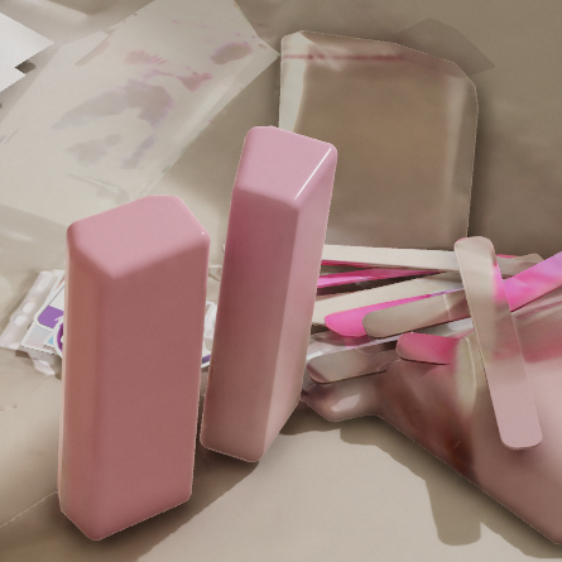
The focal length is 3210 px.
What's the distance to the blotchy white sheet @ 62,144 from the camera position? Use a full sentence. Seen from the camera, the blotchy white sheet @ 62,144 lies at a depth of 46.8in.
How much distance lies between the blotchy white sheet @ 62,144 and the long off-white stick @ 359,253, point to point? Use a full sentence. A string stretched from the blotchy white sheet @ 62,144 to the long off-white stick @ 359,253 would measure 5.1in.
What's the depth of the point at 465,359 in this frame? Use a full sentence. The image puts the point at 465,359 at a depth of 42.1in.
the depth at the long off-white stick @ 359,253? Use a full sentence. The depth at the long off-white stick @ 359,253 is 44.4in.
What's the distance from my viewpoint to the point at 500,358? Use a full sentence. In this image, the depth of the point at 500,358 is roughly 41.9in.
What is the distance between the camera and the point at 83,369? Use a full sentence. The image puts the point at 83,369 at a depth of 39.1in.
